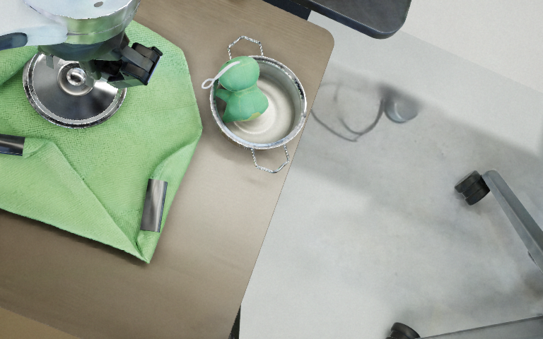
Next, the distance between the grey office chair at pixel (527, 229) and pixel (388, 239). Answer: 0.28 metres
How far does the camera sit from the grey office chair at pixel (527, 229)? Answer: 1.44 metres
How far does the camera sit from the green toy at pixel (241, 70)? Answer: 0.69 metres
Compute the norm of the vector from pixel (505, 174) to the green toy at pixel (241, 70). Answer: 1.09 metres
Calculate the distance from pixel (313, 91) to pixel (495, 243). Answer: 0.95 metres
